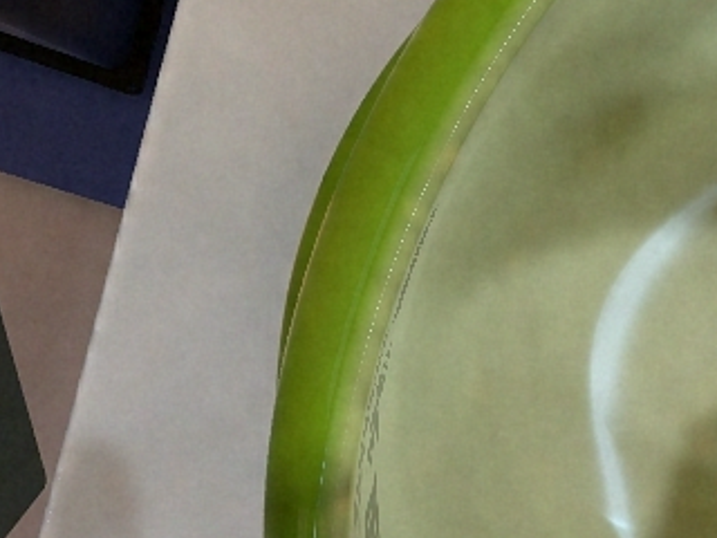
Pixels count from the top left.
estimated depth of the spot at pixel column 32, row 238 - 0.922 meters.
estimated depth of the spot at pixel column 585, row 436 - 0.101 meters.
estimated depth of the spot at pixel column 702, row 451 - 0.103 meters.
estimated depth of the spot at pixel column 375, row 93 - 0.075 meters.
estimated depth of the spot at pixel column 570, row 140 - 0.090 meters.
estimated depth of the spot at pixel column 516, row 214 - 0.091 meters.
